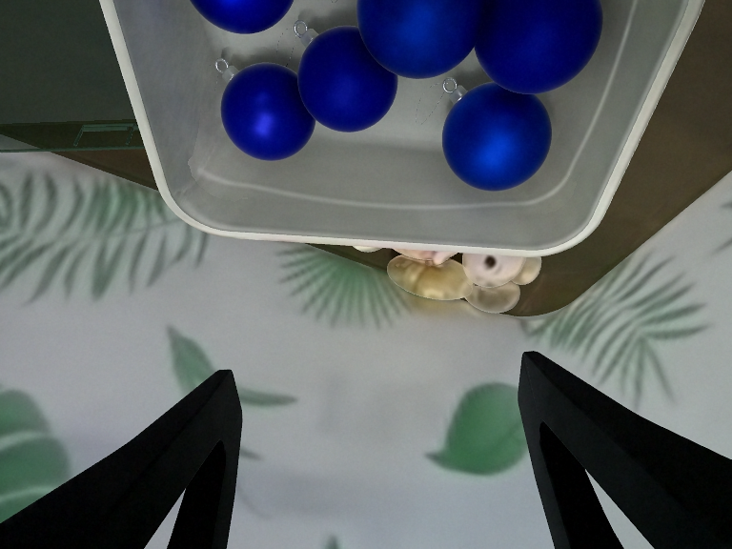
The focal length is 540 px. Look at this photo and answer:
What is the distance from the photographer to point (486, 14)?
232mm

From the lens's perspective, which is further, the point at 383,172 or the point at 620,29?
the point at 383,172

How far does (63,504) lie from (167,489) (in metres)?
0.016

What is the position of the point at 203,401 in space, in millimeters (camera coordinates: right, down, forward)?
(-29, 22, 96)

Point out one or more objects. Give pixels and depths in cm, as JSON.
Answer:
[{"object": "blue ornament ball", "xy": [326, 76], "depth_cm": 24.8}]

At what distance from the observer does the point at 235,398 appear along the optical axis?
115mm

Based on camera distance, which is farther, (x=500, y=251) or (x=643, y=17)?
(x=500, y=251)

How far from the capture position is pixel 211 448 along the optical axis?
0.320ft

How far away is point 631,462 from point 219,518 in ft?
0.236

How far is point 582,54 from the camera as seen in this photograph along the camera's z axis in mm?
229

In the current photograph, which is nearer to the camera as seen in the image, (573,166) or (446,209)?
(573,166)

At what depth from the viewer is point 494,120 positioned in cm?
25.9

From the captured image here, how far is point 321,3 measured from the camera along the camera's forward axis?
26.9cm

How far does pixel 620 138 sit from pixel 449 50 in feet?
0.280

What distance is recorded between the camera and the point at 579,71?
0.238 m

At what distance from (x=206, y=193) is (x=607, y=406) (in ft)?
0.831

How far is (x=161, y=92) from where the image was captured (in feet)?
0.822

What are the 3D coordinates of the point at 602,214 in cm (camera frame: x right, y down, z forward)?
(11.5, -2.9, 26.5)
